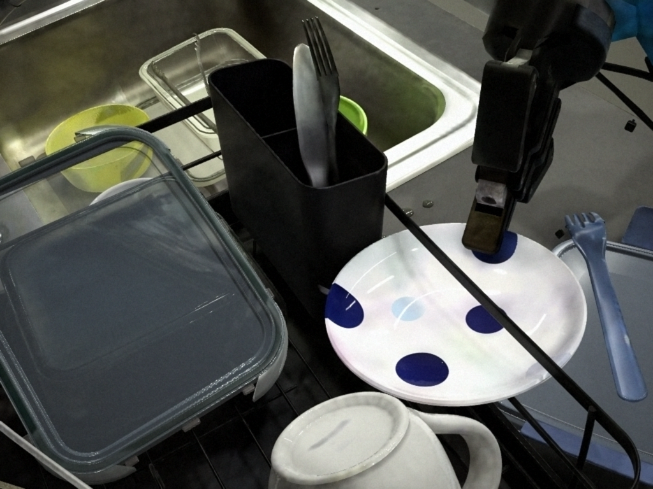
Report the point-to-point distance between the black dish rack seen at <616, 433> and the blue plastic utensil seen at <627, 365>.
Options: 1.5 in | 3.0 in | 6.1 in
6.1 in
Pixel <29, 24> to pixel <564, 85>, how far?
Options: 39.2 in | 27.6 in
27.6 in
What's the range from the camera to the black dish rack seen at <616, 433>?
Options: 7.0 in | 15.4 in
15.4 in
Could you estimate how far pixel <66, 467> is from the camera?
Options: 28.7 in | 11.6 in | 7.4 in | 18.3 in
18.3 in
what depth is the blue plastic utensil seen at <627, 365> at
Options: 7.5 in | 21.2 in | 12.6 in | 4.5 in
21.2 in
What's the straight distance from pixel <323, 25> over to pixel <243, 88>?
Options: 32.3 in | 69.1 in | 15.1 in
15.1 in
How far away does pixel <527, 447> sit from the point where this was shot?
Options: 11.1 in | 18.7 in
18.7 in
